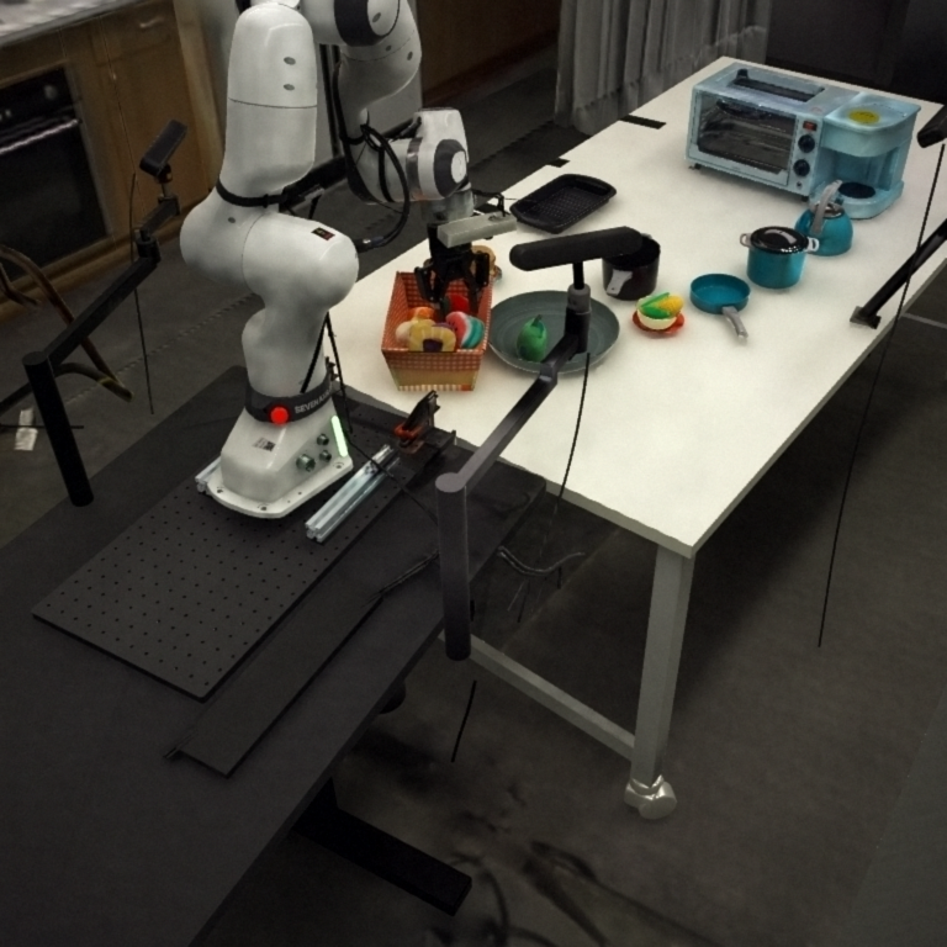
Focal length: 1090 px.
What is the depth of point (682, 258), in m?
2.245
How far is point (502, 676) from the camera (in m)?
2.210
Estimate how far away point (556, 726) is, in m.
2.290
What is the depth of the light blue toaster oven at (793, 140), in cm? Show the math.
Physical size ≈ 47.7 cm
Opposite edges: (689, 116), (904, 166)
Apparent size = √((904 - 689)² + (166 - 116)²) = 221 px
Distance = focal length × physical size / apparent size = 1090 × 47.7 / 221 = 235.3 cm
